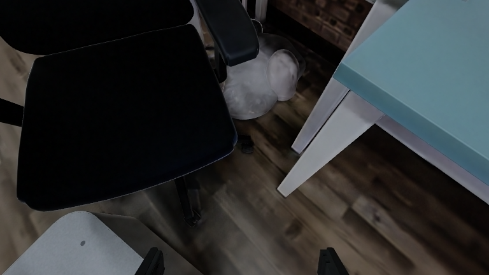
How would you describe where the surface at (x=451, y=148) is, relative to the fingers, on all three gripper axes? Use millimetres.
Estimate: 200 mm right, 26 mm up and 101 mm forward.
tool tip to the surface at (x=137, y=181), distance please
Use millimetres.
It's 449 mm.
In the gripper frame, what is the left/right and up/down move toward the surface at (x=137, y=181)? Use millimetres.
In the tool frame, pointing the fingers straight at the surface at (x=137, y=181) calls for a shift of 248 mm left and 148 mm down.
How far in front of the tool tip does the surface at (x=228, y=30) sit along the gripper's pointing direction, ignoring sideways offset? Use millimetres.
Something like 340 mm.
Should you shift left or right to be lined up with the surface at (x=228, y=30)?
Pretty sure it's left.
